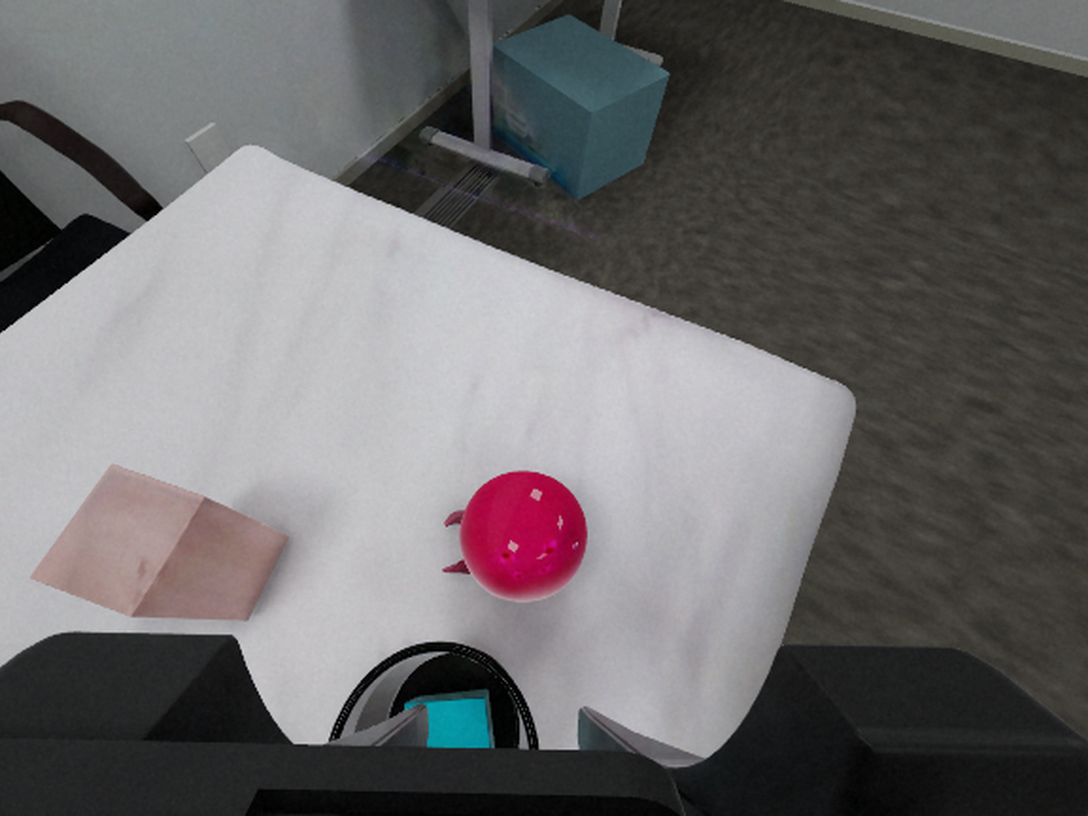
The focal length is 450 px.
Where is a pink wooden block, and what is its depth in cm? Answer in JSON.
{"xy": [129, 563], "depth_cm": 21.9}
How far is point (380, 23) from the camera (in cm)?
139.4
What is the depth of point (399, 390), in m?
0.379
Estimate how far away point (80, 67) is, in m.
0.871
